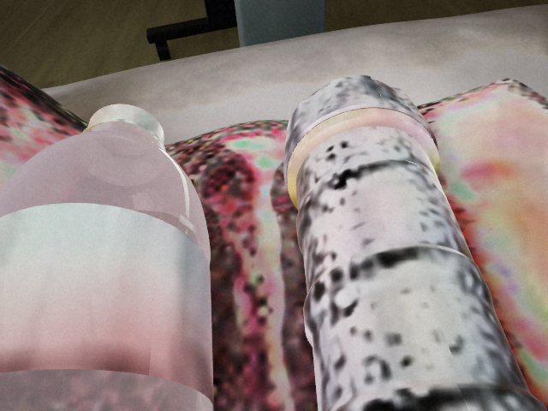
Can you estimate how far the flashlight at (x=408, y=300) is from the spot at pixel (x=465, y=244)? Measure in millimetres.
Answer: 28
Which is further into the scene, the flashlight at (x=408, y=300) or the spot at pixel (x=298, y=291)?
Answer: spot at pixel (x=298, y=291)
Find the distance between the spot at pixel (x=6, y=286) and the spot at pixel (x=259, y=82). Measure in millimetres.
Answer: 259
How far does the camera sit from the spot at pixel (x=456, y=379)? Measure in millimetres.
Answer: 65
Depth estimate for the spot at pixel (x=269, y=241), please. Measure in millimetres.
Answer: 131
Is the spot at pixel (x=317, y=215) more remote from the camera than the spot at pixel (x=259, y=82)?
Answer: no
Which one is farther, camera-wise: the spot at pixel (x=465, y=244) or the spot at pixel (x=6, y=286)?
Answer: spot at pixel (x=465, y=244)
